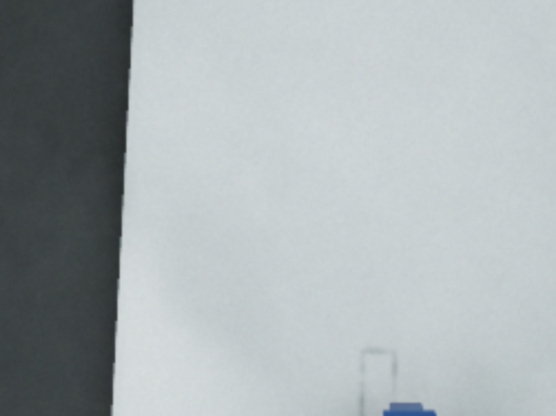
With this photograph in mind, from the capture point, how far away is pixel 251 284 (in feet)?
0.438

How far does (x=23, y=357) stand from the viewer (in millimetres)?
148

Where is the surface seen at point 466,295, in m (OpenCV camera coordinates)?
(0.042, 0.019, 0.125)

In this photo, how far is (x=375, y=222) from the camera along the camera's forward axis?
0.129 m

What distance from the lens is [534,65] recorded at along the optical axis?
0.125 meters

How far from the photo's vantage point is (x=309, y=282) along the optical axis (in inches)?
5.17

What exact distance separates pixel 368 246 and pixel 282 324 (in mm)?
26

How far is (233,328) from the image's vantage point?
5.26 inches

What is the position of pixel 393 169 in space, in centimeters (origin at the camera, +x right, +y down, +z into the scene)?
(2.6, -0.9, 12.9)

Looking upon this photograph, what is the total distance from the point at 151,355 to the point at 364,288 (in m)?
0.050

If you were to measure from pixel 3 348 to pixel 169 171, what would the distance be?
2.27 inches

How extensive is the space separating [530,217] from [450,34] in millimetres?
46

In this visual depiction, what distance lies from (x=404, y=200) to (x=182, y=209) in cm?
5.0

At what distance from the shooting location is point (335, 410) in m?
0.129

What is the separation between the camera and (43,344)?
14.8 centimetres

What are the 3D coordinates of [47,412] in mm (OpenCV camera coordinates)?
(-52, 47, 146)

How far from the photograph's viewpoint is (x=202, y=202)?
137 mm
